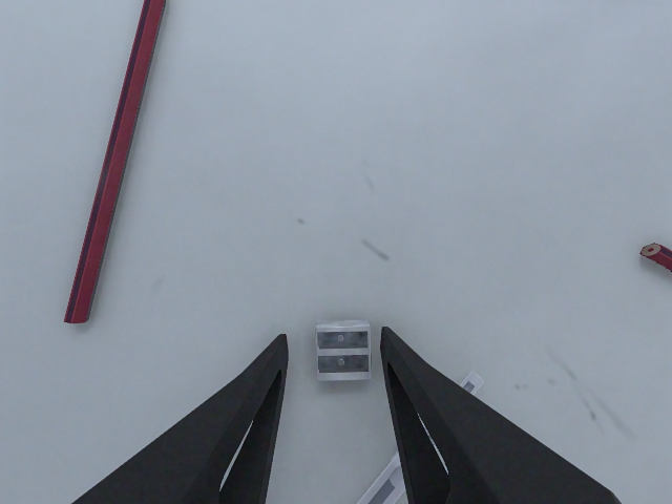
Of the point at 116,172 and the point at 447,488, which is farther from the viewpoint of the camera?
the point at 116,172

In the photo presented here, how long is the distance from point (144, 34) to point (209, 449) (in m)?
0.18

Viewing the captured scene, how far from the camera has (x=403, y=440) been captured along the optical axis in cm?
8.1

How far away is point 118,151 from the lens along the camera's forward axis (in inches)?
4.64

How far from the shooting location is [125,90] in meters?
0.12

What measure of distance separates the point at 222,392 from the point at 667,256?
0.676 ft

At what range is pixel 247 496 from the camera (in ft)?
0.24

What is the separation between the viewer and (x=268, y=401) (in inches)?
3.60

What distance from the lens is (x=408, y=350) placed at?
0.08m

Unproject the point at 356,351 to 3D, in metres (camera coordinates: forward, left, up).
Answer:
(0.107, -0.009, -0.045)

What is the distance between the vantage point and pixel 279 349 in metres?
0.10

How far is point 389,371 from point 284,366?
0.04 metres

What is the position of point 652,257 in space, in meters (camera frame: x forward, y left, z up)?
(0.118, -0.161, -0.003)

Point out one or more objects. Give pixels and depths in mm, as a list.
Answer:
- silver pencil sharpener [353, 344]: 106 mm
- red pencil [148, 33]: 122 mm

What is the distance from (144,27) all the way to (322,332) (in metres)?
0.18

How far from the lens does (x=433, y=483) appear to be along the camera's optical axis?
73 mm

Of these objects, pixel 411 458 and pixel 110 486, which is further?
pixel 411 458

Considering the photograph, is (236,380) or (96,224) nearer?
(236,380)
